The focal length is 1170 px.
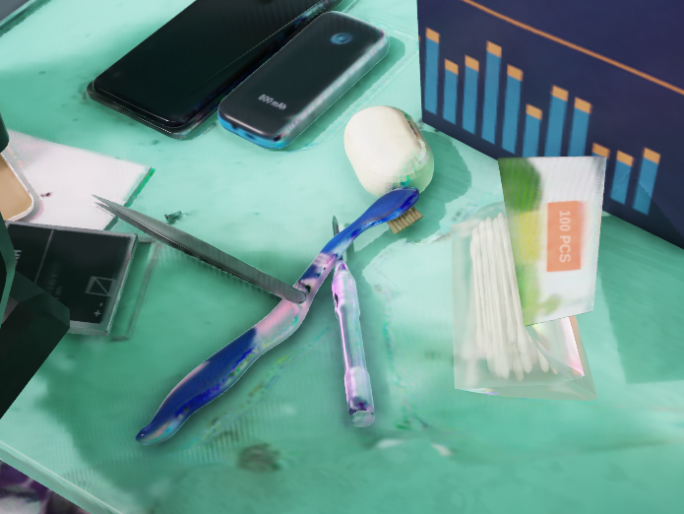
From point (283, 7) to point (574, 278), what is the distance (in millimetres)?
300

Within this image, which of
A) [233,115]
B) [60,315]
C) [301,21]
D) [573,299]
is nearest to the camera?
[60,315]

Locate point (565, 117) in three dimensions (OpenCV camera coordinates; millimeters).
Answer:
(111, -69, 585)

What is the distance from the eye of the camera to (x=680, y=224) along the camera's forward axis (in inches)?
22.91

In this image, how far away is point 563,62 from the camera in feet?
1.846

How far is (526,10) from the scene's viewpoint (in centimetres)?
55.7

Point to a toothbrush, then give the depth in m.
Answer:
(166,421), 0.521 m

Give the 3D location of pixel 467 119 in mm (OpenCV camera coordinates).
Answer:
(68, -74, 634)

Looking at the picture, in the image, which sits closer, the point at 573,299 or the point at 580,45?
the point at 573,299

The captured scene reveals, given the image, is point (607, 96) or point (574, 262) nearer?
point (574, 262)

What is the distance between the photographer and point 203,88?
67.5cm

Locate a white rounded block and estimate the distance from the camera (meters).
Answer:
(395, 156), 0.607 meters

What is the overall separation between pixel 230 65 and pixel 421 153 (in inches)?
5.67

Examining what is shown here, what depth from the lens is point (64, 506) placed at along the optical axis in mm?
846

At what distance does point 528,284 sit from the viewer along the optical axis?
51.9cm

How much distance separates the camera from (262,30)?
71.1cm

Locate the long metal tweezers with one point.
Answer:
[240,271]

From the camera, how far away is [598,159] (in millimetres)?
570

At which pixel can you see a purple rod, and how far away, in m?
(346,313), 0.557 m

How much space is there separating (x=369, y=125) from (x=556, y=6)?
0.126 meters

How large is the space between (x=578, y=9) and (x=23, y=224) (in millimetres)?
297
